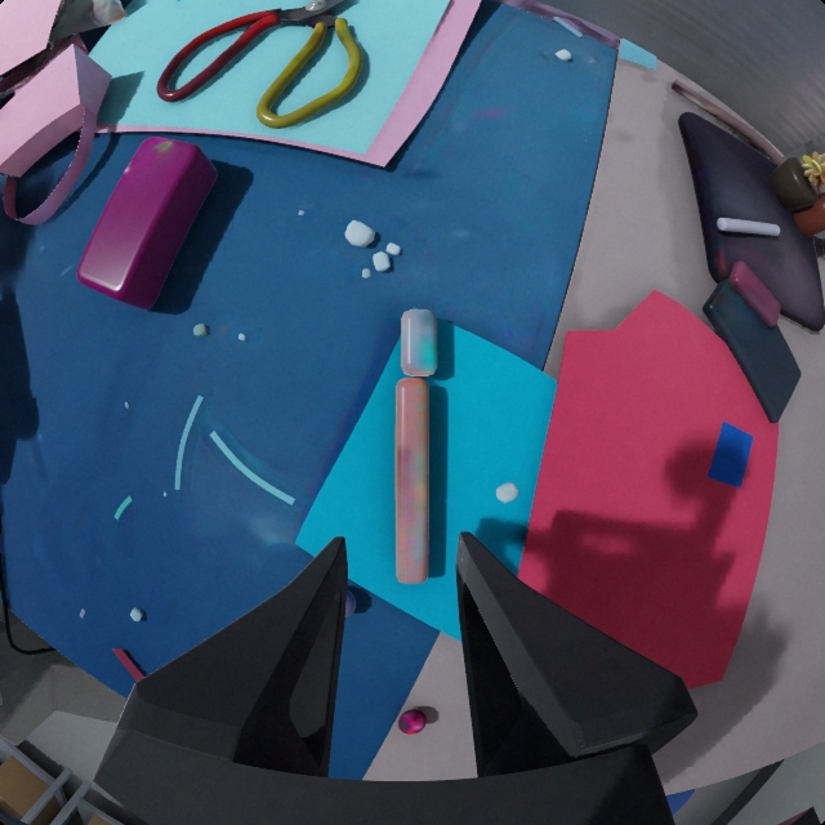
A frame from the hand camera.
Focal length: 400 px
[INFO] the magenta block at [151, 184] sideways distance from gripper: left by 4.8 inches
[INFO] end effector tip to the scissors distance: 12.5 inches
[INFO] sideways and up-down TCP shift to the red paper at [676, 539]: right by 6.0 inches and down by 2.2 inches
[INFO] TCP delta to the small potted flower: right by 10.5 inches, up by 6.6 inches and forward by 4.5 inches
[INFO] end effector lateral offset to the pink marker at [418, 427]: right by 0.3 inches
